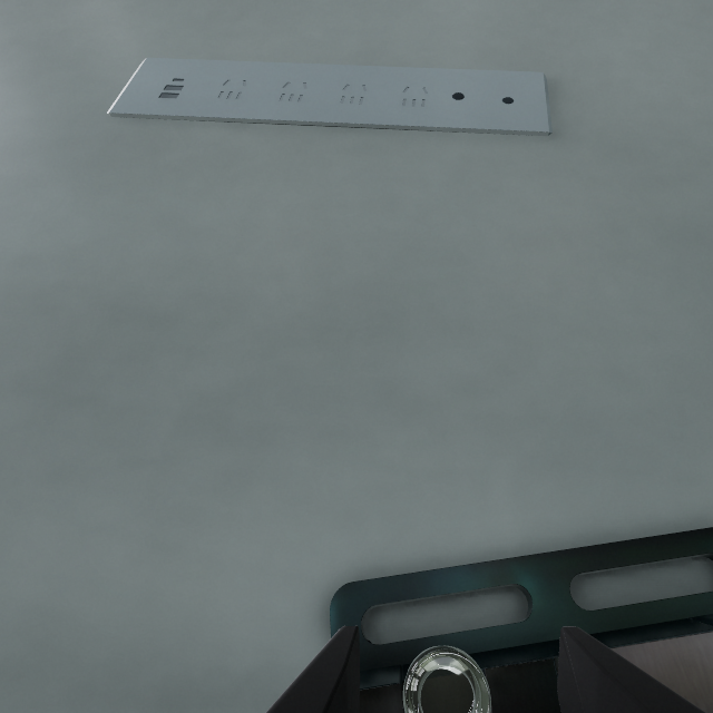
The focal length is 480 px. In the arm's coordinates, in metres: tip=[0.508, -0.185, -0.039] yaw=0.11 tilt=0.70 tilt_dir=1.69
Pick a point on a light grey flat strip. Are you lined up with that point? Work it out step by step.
Light grey flat strip: pixel (302, 95)
Spot straight below the gripper: (447, 655)
Error right in the image ~ -0.082 m
Error up in the image ~ 0.327 m
Image right, in the arm's axes = (cos(yaw), sin(yaw)) = (cos(0.11), sin(0.11)) = (0.994, 0.110)
Image up, in the arm's axes = (-sin(yaw), cos(yaw)) = (-0.110, 0.994)
Move = error right * image right + error up * image up = -0.082 * (0.994, 0.110) + 0.327 * (-0.110, 0.994) = (-0.117, 0.316) m
New position = tip + move = (0.508, -0.185) + (-0.117, 0.316) = (0.391, 0.131) m
Length of the move = sqrt((-0.117)**2 + 0.316**2) = 0.337 m
Lined up (within 0.02 m)? 0.337 >= 0.02, so no
